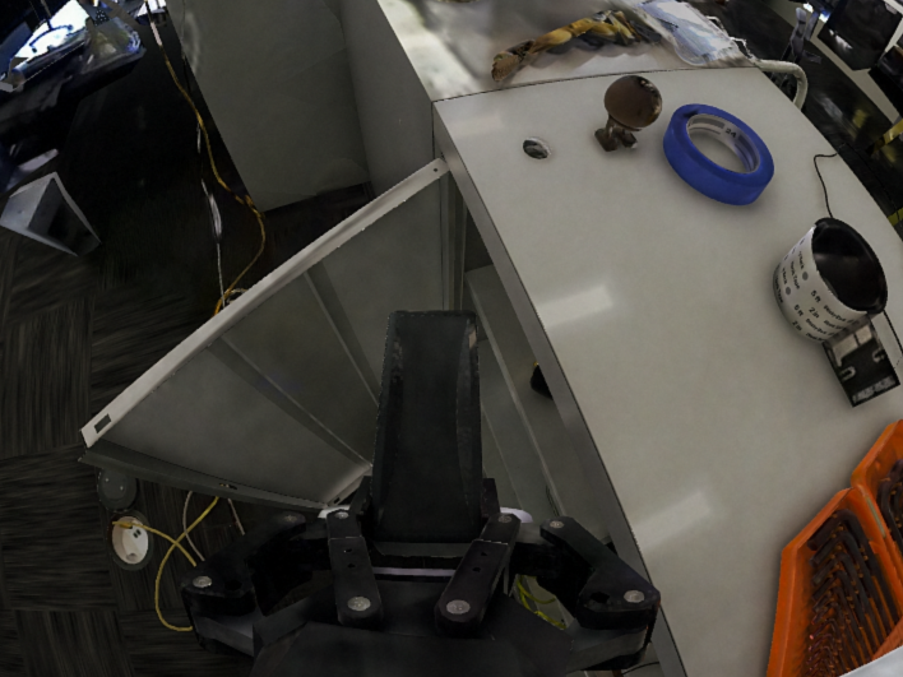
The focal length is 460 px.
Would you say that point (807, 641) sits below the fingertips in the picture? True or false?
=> True
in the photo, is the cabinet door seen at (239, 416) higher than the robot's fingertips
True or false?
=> True
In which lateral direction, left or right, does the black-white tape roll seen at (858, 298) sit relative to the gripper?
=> right
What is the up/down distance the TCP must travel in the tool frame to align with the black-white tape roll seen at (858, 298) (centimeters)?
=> 8.4 up
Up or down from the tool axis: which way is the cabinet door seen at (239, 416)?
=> down
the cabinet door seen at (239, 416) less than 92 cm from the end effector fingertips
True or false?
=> True
